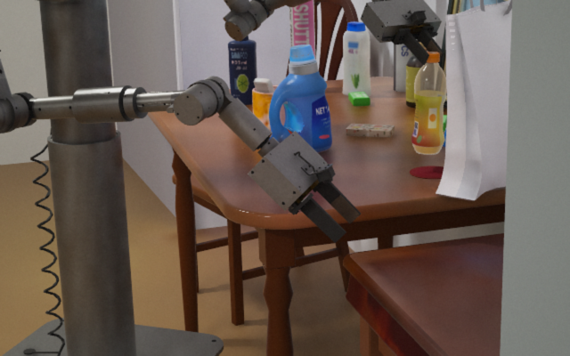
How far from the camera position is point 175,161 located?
3.020 m

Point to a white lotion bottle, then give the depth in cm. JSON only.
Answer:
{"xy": [358, 65], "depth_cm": 292.2}

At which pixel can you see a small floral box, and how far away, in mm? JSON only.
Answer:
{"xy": [356, 132], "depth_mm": 2526}

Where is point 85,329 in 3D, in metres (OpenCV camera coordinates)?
(-0.439, 0.335, 2.313)

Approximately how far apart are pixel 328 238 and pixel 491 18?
0.540m

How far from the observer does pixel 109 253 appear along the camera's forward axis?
227.6cm

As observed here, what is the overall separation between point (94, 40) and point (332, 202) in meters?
0.717

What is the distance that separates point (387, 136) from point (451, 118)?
504 mm

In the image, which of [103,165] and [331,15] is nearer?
[103,165]

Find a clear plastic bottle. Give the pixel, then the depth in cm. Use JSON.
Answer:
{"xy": [429, 119], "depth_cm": 218.0}

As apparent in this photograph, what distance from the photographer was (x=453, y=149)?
201.9 centimetres

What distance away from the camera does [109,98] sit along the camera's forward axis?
1.702 m

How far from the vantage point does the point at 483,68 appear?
2.016 m

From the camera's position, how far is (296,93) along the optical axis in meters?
2.325

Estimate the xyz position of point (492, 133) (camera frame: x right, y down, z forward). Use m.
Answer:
(0.404, -0.087, 2.033)

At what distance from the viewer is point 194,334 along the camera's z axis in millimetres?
2591

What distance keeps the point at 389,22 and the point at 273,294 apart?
2.008 feet

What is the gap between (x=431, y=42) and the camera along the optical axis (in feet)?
7.189

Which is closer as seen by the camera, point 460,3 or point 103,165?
point 103,165
